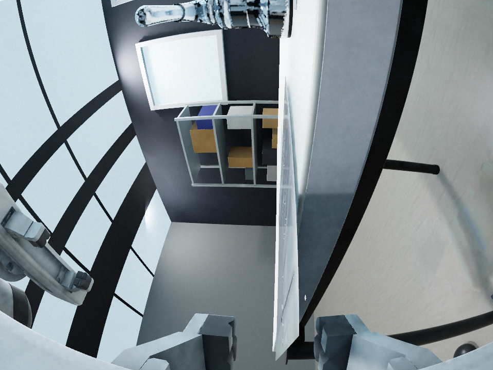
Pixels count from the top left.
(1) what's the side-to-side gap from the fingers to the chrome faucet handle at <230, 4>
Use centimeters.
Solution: Left by 2.9 centimeters.
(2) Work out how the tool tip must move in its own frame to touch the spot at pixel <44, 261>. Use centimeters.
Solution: Left by 25.3 centimeters, then down by 1.5 centimeters, then forward by 9.8 centimeters.
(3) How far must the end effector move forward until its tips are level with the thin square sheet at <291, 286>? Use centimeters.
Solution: 1.8 centimeters.
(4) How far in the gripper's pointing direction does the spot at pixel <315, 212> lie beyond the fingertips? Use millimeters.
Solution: 31 millimeters.
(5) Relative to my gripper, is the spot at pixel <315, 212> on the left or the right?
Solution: Right.
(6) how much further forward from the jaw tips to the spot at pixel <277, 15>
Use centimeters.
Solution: 4.3 centimeters.
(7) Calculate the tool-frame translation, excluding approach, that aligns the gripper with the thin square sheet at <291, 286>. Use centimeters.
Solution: Right by 0.7 centimeters, then up by 1.3 centimeters.
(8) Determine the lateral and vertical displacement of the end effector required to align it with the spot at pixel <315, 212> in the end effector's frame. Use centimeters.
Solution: Right by 1.9 centimeters, then up by 4.4 centimeters.
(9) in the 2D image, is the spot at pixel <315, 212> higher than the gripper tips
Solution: Yes.
